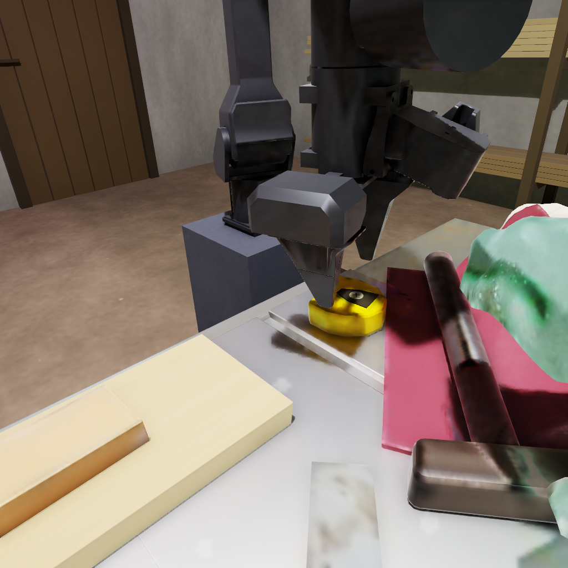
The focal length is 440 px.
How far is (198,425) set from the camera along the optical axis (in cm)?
24.8

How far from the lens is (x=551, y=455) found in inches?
8.34

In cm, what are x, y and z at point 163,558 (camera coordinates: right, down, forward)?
(-5.5, 12.6, 20.1)

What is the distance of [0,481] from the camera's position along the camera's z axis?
19.9cm

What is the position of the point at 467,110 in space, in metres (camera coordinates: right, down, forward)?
(0.122, -0.115, 0.291)

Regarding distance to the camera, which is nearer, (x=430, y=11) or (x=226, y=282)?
(x=430, y=11)

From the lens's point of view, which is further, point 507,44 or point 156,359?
point 156,359

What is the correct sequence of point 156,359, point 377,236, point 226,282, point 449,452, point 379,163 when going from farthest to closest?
point 226,282
point 377,236
point 156,359
point 379,163
point 449,452

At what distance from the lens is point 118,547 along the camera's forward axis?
0.205 m

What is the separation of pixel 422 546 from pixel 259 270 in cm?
34.5

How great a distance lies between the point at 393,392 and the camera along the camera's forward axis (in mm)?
286

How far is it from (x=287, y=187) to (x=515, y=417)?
19.0 centimetres

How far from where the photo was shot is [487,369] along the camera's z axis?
0.890ft

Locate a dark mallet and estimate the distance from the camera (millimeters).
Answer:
[523,477], 202 millimeters

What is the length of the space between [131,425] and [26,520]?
0.193 ft

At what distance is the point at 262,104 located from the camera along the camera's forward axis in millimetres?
455

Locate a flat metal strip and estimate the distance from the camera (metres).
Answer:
(343,486), 0.227 metres

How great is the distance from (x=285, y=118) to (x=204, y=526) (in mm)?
395

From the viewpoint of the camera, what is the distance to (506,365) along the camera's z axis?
0.964 feet
